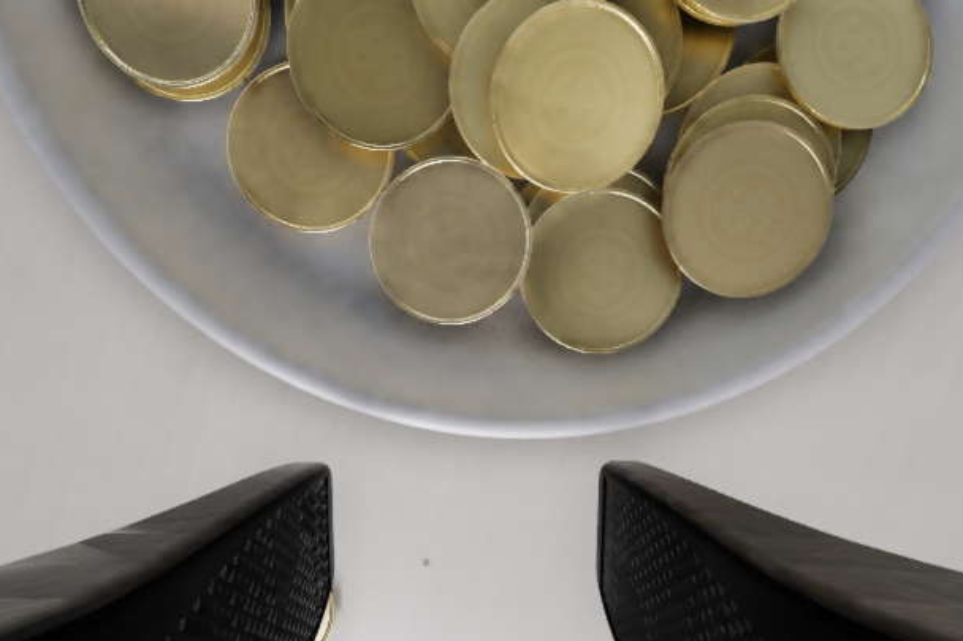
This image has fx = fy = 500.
To line the gripper up with the gold coin seen at <738, 185>, it needs to move 2.1 in to the right.
The gripper's vertical error to the spot at <160, 78>, expressed in its own frame, is 3.0 in up.
The end effector reaches the spot at <900, 358> with its fingertips after moving 3.9 in to the right, 0.8 in up and 1.4 in forward.
